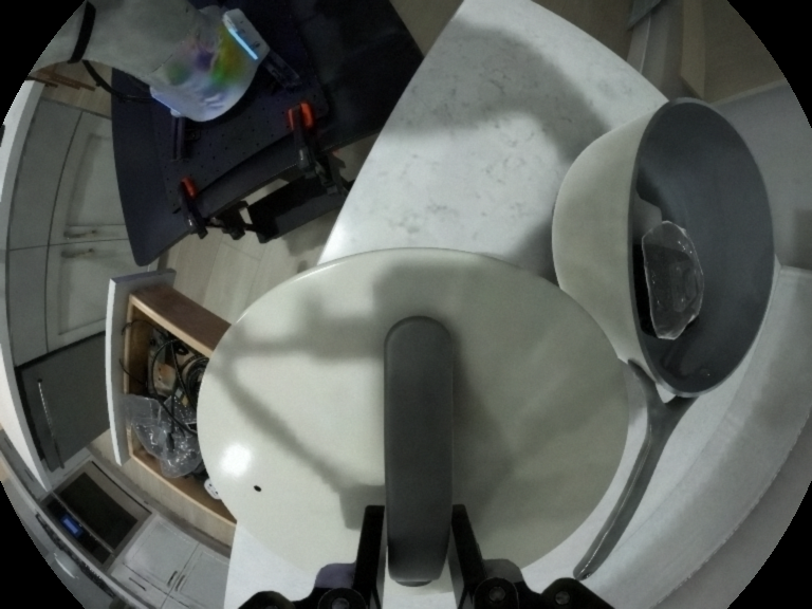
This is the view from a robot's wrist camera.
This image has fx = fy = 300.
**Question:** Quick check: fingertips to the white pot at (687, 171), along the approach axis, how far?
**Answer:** 11.7 centimetres

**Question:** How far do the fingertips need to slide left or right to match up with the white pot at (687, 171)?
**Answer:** 26.0 centimetres right

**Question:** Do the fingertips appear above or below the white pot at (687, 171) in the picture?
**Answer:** below

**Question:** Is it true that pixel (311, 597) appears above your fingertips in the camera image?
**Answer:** no

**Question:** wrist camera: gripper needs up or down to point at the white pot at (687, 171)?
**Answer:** up

